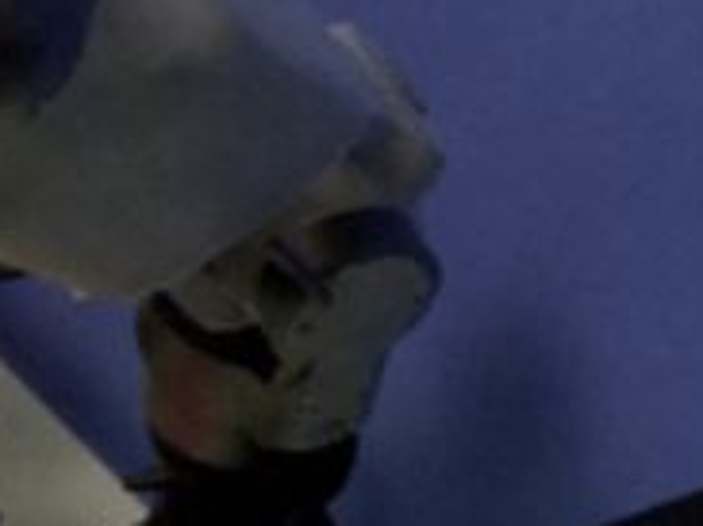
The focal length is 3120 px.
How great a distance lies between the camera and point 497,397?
1177mm

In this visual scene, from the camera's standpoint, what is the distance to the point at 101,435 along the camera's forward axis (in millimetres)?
1526

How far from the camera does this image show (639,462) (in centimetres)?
110.0

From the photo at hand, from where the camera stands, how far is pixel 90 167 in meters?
0.780

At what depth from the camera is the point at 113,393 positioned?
150.0 centimetres

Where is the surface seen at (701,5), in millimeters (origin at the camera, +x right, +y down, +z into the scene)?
(112, -82, 998)

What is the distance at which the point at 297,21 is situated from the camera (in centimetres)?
85.5

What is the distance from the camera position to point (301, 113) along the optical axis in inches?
32.93

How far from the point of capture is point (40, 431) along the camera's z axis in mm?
1528

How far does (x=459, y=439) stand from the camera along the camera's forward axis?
121.1cm

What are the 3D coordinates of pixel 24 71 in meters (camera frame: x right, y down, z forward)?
(-0.075, -0.044, 0.715)
